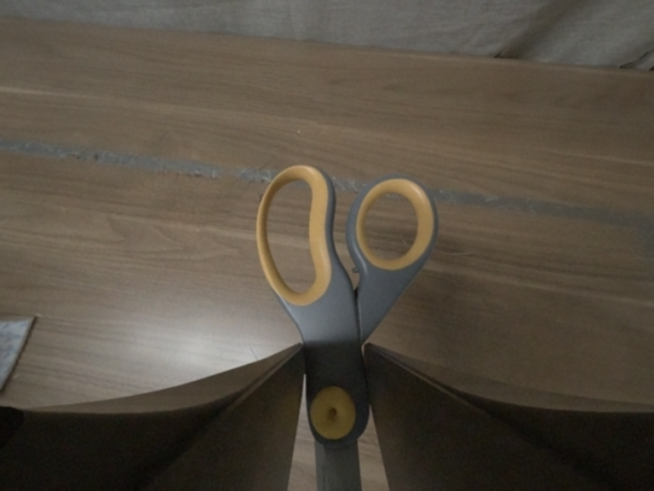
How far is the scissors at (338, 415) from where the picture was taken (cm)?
7.9 cm
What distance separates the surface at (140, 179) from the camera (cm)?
26.9 cm
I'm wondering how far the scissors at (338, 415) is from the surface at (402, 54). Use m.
0.453 m
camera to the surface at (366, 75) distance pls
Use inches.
12.7 in
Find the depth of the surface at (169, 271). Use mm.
229 mm
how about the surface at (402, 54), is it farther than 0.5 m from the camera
no
